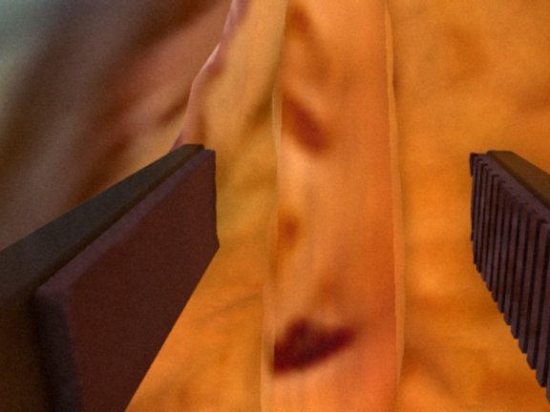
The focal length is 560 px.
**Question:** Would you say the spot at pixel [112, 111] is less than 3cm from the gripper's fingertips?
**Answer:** Nope

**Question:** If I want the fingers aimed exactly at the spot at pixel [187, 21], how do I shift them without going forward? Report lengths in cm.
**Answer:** 3.8 left; 3.7 up

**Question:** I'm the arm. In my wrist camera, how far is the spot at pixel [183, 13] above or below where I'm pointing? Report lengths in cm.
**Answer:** 3.9 up

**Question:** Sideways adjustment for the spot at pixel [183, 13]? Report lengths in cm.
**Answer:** 3.8 left

